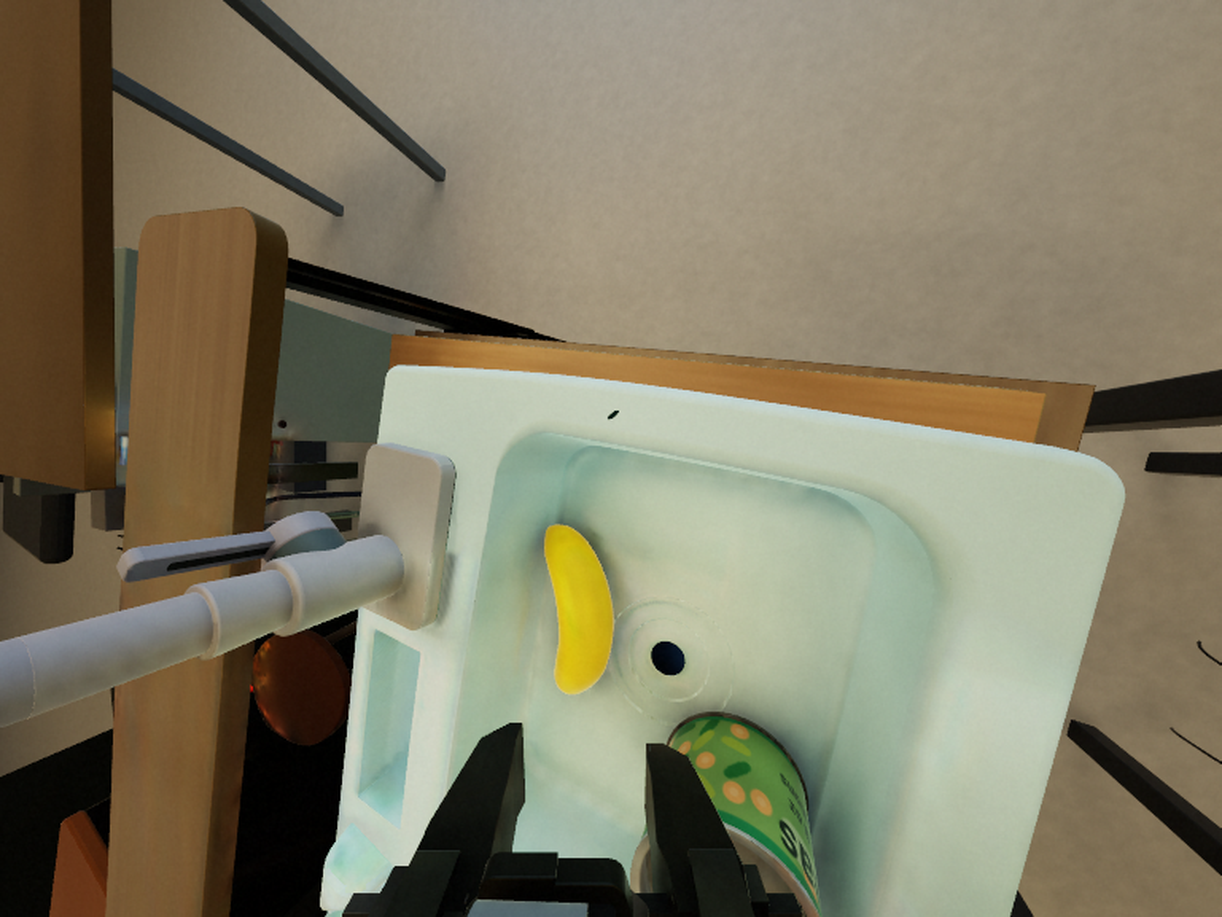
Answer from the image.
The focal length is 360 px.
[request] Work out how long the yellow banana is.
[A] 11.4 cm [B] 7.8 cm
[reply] B
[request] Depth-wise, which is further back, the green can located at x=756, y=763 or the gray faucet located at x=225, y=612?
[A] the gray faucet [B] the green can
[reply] B
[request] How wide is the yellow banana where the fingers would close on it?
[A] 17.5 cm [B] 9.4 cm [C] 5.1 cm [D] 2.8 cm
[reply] D
